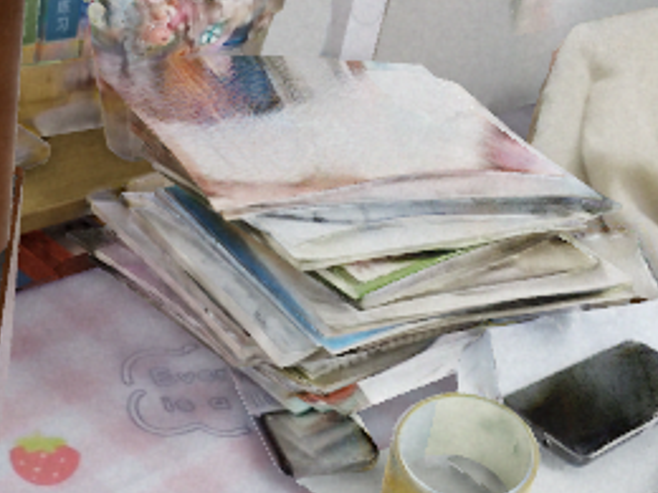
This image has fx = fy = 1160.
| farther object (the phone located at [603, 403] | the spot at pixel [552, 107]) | The spot at pixel [552, 107] |
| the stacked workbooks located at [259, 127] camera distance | 73 cm |
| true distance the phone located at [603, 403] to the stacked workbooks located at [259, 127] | 28 cm |
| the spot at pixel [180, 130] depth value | 71 cm |
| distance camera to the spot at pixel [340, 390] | 68 cm |
